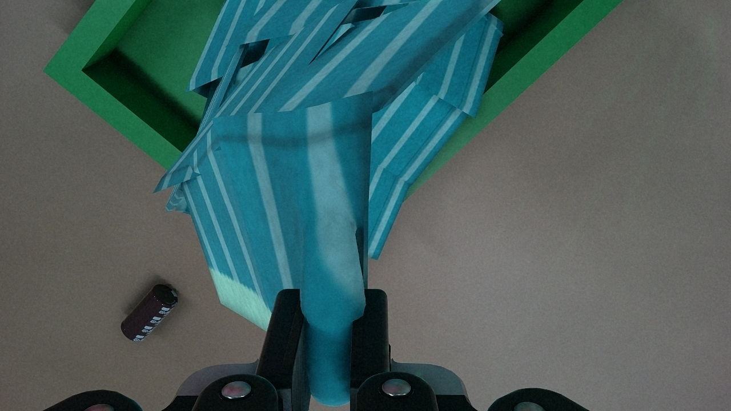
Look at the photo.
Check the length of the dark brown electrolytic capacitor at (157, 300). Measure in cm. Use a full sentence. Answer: In real life, the dark brown electrolytic capacitor at (157, 300) is about 6.7 cm long.
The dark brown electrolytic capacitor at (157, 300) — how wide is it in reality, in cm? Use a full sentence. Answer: The real width of the dark brown electrolytic capacitor at (157, 300) is roughly 3.0 cm.
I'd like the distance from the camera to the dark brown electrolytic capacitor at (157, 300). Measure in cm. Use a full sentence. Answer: The distance from the camera to the dark brown electrolytic capacitor at (157, 300) is 62.4 cm.
